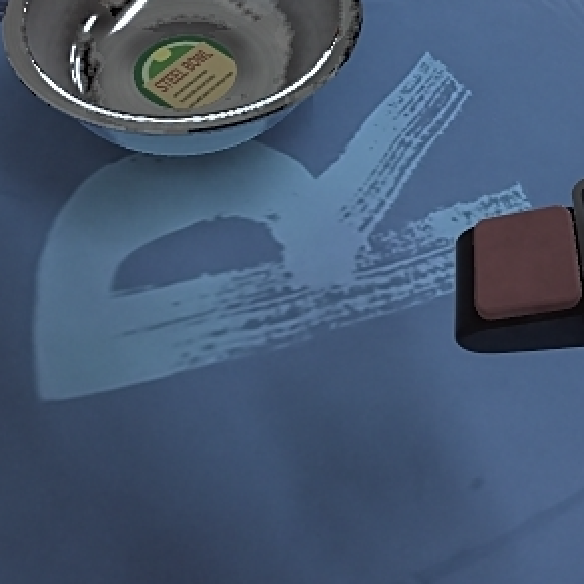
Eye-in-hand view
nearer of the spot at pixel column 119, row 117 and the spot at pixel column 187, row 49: The spot at pixel column 119, row 117.
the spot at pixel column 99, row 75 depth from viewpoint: 229 millimeters.
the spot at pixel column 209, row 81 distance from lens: 233 millimeters.
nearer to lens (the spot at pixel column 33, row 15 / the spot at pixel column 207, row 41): The spot at pixel column 33, row 15.
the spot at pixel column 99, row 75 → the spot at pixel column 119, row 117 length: 78 millimeters.
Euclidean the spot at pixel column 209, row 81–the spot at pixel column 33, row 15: 80 millimeters.
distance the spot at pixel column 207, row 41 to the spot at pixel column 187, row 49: 10 millimeters.
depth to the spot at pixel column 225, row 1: 249 millimeters.
